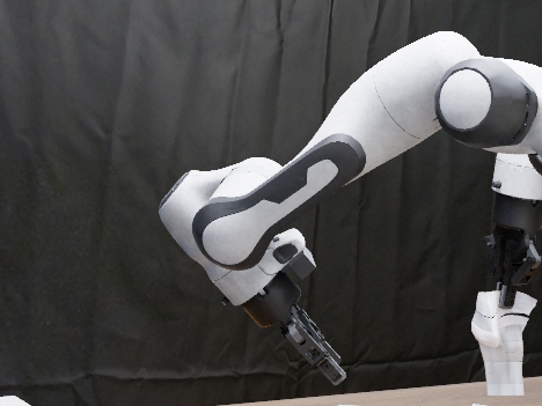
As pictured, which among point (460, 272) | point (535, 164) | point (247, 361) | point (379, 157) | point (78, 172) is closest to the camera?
point (379, 157)

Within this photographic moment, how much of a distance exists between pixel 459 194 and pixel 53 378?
2.713 feet

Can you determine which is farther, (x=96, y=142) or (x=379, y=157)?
(x=96, y=142)

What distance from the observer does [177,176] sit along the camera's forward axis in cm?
261.8

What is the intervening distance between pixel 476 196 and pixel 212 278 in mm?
902

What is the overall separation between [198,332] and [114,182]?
0.30 metres

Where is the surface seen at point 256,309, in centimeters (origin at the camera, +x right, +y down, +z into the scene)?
(-1.9, 14.3, 216.4)

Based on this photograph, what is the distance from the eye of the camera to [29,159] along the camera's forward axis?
8.123 feet

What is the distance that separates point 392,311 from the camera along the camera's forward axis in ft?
9.46

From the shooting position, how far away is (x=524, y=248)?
233.8 centimetres

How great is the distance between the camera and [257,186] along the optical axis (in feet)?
6.57

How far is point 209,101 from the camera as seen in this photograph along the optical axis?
262.4 cm

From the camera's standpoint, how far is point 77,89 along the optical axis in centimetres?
249.8

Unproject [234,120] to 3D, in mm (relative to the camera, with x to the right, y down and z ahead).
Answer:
(-60, -135, 2654)

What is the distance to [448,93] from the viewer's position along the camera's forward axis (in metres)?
1.82

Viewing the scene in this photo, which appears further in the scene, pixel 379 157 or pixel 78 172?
pixel 78 172

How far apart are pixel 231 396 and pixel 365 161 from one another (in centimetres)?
87.8
